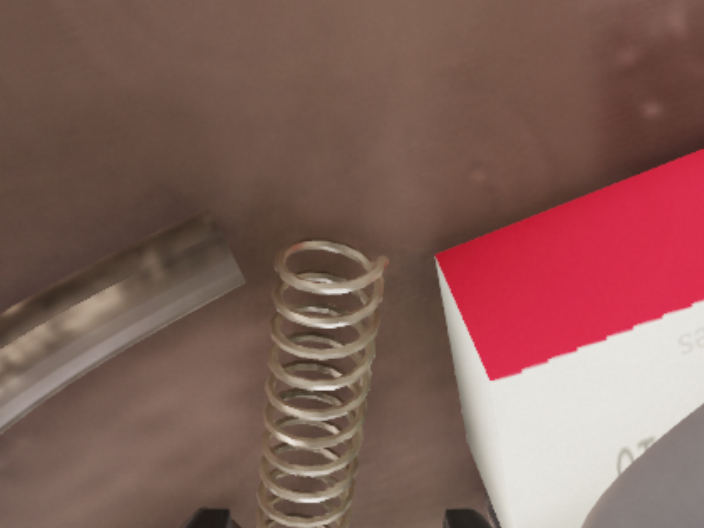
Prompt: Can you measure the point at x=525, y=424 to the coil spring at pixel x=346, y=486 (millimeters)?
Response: 23

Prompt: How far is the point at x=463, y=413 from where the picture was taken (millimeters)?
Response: 139

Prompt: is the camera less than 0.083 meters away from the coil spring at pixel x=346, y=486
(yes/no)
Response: no

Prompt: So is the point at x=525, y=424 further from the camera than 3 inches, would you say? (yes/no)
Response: yes

